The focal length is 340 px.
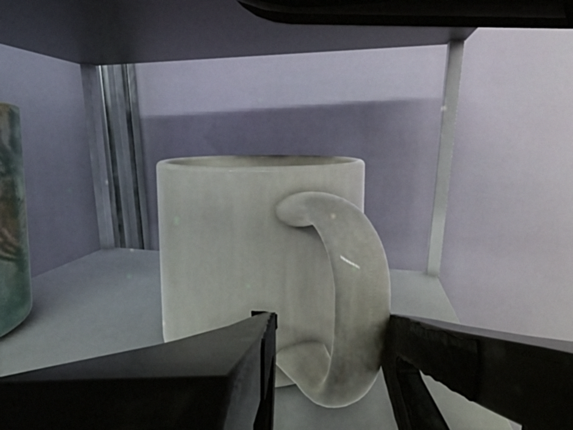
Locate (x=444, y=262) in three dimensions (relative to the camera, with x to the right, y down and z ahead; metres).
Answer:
(0.153, 0.046, 0.332)

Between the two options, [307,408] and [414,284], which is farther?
[414,284]

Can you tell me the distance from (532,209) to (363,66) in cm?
19.7

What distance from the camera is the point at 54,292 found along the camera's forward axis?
0.738 ft

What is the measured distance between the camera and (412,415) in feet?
0.252

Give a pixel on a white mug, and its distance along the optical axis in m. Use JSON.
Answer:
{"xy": [276, 209], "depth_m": 0.118}

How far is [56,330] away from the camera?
18.0cm

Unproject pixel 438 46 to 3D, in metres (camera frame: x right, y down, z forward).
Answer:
(0.131, -0.145, 0.297)

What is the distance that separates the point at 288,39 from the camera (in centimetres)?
21.4

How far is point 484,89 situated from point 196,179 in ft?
0.920

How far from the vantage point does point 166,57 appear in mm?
259

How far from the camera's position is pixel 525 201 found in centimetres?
30.1

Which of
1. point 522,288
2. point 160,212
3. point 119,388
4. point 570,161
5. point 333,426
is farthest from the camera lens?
point 522,288

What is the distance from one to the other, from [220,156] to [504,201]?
0.257 meters

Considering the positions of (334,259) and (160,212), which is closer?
(334,259)

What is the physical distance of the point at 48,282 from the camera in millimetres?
241

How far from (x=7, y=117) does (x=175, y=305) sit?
122 millimetres

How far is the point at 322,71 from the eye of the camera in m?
0.330
